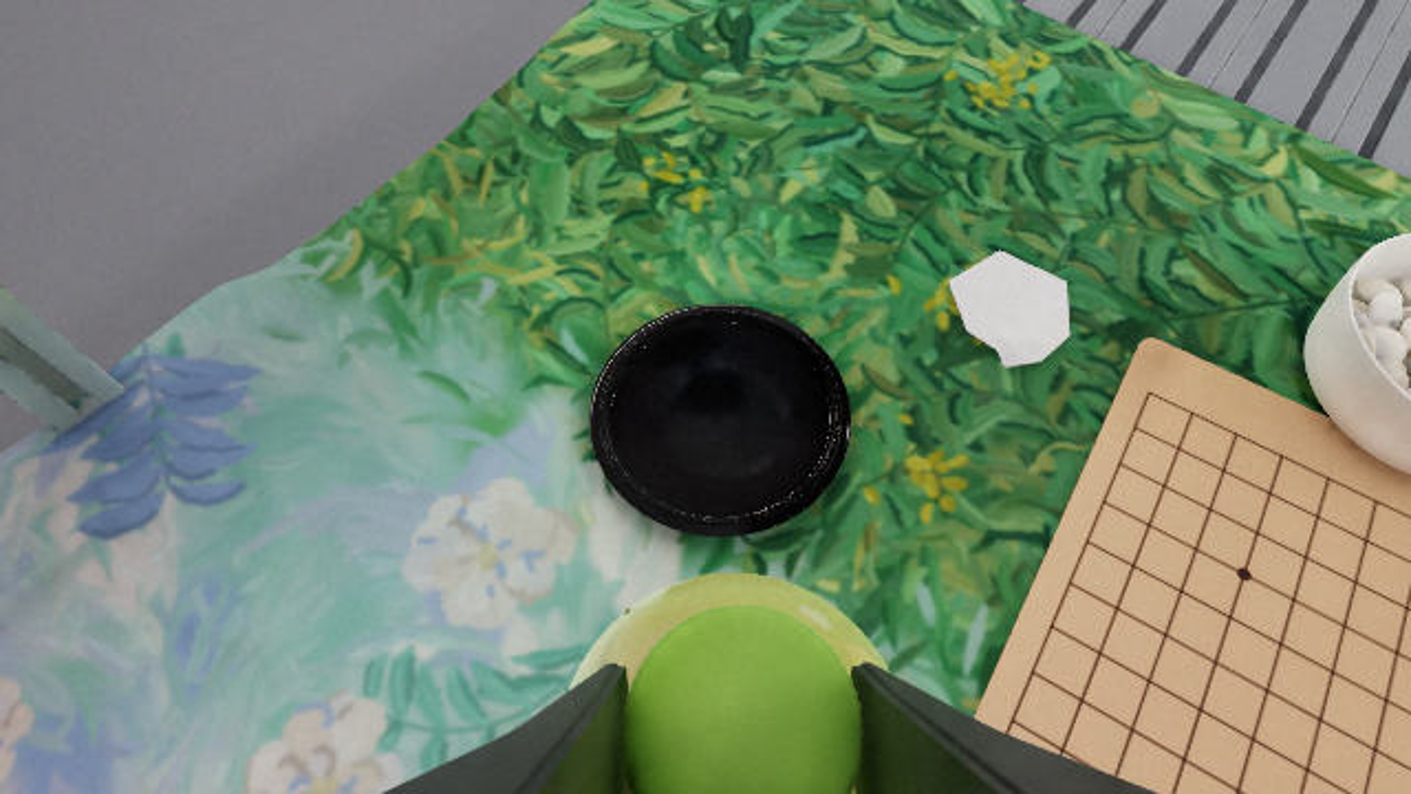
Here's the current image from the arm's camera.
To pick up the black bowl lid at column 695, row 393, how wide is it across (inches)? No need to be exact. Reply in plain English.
Edge to edge, the black bowl lid at column 695, row 393 spans about 5 in.
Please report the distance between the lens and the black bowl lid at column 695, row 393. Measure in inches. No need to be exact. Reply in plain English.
Along the camera's viewing axis, the black bowl lid at column 695, row 393 is 17 in out.
